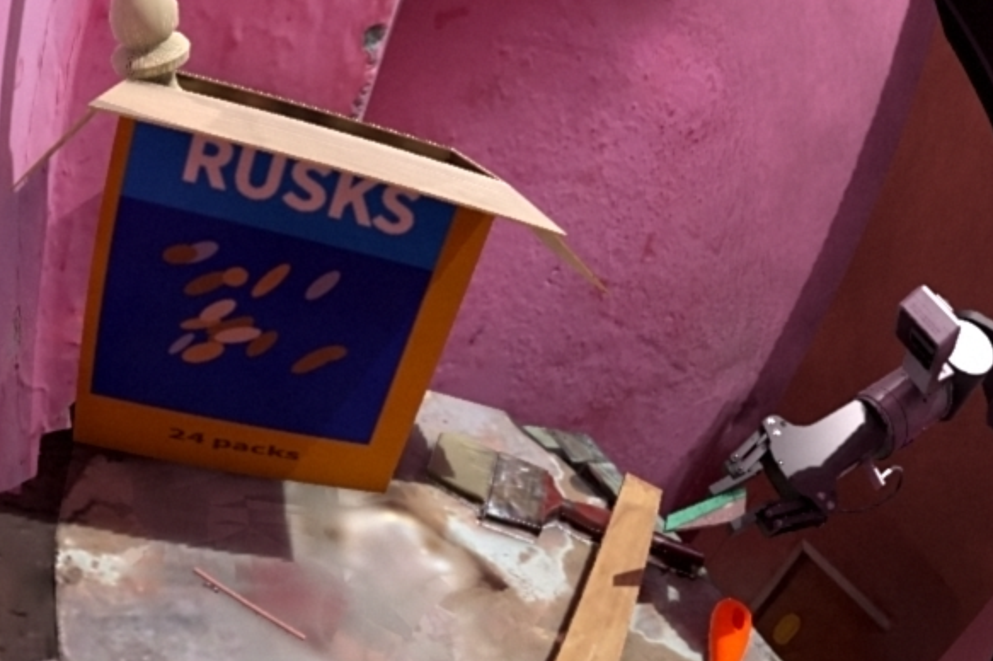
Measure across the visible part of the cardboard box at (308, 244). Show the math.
True size ≈ 24.7 cm
Endpoints: (251, 475), (341, 116)
Size in the image = √((341 - 251)² + (475 - 116)²) = 370 px
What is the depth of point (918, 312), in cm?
31.2
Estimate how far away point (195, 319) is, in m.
0.355
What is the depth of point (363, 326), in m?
0.381
